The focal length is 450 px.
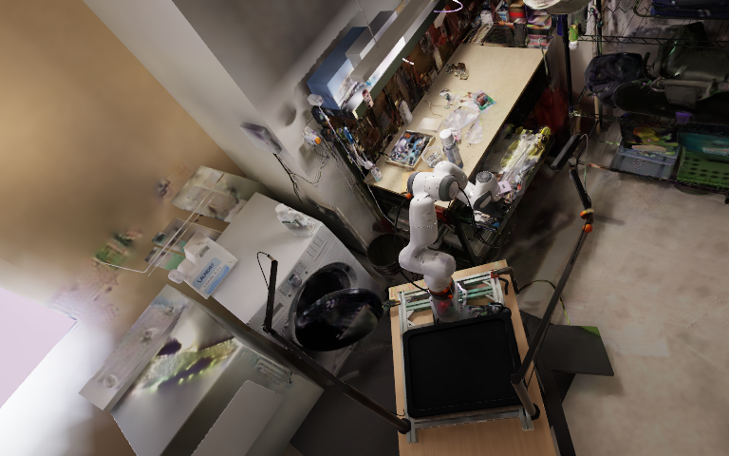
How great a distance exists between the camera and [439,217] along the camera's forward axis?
7.828 ft

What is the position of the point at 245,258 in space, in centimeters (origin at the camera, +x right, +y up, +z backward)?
(-69.6, -18.0, -261.4)

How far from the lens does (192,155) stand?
9.077 feet

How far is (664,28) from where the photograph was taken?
2.52m

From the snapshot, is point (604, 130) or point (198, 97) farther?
point (604, 130)

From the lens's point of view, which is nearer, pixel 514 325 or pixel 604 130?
pixel 514 325

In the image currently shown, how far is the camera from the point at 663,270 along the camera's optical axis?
8.477ft

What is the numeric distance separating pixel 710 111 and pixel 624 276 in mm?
988

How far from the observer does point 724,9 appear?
1843 mm

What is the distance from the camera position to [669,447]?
2139 mm

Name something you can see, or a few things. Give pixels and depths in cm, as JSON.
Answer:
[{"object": "small white jug", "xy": [292, 219], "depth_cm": 240.1}, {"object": "large white jug", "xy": [196, 266], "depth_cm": 243.5}, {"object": "washing machine door", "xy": [338, 331], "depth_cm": 258.5}, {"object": "wooden tray", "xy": [394, 153], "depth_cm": 263.7}, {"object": "black tote", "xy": [438, 386], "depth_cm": 179.7}]

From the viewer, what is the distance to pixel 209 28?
174.7 centimetres

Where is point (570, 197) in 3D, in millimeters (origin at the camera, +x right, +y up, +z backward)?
(1419, 212, -3075)

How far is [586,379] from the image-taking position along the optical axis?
2436 millimetres

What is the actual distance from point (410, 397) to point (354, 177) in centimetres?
132.7

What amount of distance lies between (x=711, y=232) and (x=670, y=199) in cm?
30.4

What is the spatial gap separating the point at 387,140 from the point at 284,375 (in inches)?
60.97

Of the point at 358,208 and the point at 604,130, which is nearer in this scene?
the point at 358,208
